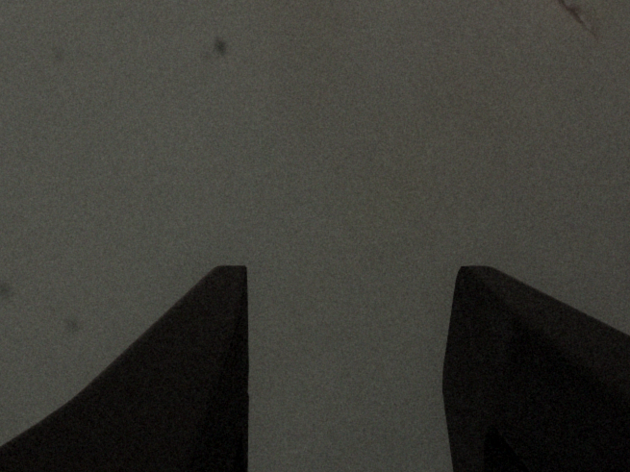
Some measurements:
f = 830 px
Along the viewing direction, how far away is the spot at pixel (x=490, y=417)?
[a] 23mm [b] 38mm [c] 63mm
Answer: c
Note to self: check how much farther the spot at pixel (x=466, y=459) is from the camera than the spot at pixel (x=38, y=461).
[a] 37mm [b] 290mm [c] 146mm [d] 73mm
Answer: a
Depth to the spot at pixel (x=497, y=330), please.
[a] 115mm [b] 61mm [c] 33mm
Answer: b
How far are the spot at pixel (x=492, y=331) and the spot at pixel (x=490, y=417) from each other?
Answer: 7mm.
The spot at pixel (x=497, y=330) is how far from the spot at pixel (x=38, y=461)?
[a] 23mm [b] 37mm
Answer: b
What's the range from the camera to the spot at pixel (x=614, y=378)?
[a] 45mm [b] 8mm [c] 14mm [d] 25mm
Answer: a
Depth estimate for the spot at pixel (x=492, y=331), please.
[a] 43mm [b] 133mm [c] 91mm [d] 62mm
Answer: d
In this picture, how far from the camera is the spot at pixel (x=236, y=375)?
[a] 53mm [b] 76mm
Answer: a
